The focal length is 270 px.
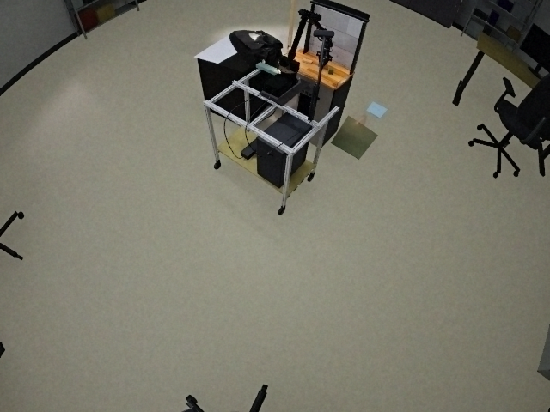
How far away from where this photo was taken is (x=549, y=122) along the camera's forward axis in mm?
1196

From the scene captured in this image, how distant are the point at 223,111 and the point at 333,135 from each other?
956 millimetres

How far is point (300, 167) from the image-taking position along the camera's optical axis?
1.540 m

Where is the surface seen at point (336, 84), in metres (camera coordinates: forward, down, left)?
(1.377, -0.677, -0.342)

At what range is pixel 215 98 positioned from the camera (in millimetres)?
1284

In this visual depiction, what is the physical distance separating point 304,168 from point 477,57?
232.6 cm

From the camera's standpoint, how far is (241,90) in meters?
1.620

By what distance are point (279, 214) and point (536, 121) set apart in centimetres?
207.4

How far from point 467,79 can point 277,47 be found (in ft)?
7.166

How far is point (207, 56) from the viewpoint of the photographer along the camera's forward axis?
5.143 ft

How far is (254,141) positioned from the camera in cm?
157.6

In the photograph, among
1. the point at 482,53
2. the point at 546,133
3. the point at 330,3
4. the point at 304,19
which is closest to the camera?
the point at 304,19

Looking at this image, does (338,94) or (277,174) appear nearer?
(277,174)

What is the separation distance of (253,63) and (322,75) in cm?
42.5

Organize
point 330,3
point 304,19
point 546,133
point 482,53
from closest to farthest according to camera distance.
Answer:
point 304,19
point 330,3
point 546,133
point 482,53

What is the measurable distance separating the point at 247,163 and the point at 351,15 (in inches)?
40.42

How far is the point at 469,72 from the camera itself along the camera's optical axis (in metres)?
2.098

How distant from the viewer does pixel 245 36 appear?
5.360ft

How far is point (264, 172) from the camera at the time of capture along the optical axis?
143.5cm

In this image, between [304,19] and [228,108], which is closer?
[304,19]

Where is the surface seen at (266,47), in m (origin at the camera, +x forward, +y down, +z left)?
(1.570, -1.042, 0.054)

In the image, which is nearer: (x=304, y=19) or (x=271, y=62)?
(x=304, y=19)

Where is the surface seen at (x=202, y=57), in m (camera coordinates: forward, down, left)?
(1.563, -0.988, 0.481)
